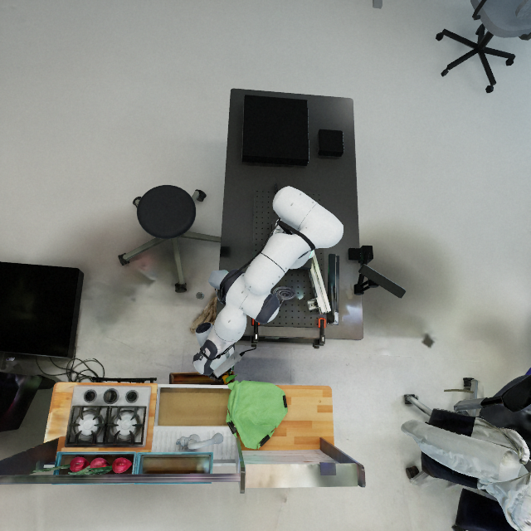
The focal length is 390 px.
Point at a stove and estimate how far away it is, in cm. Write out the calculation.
Pixel: (119, 425)
Endpoints: (69, 416), (148, 416)
Size in pixels = 148 − 69 = 79 px
True size ≈ 29.5 cm
Depth = focal length × true size / size in pixels = 390 × 29.5 / 79 = 145.6 cm
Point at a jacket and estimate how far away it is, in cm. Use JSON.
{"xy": [485, 467], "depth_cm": 138.2}
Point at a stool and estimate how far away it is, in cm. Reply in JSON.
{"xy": [172, 220], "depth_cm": 198.2}
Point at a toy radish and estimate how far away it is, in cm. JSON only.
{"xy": [119, 465], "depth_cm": 133.3}
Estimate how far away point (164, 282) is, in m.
2.294
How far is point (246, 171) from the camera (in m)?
1.776
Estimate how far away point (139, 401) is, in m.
1.542
